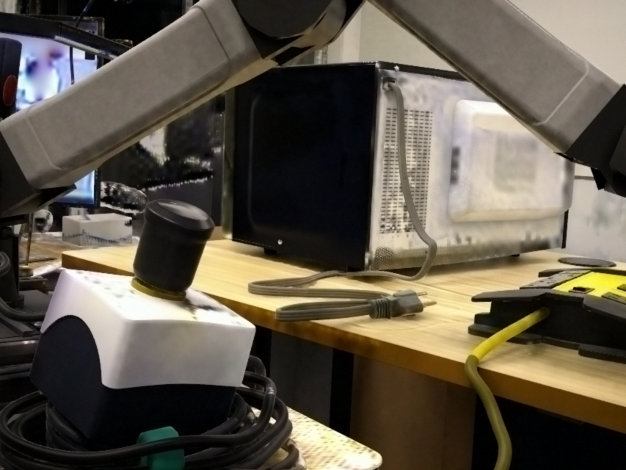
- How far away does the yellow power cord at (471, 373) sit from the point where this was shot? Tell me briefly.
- Around 606 mm.
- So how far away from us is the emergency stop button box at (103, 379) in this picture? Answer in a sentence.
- I'd estimate 365 mm.
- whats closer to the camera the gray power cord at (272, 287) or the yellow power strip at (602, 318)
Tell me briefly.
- The yellow power strip, it seems.
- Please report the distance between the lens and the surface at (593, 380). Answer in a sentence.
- I'd estimate 597 mm.
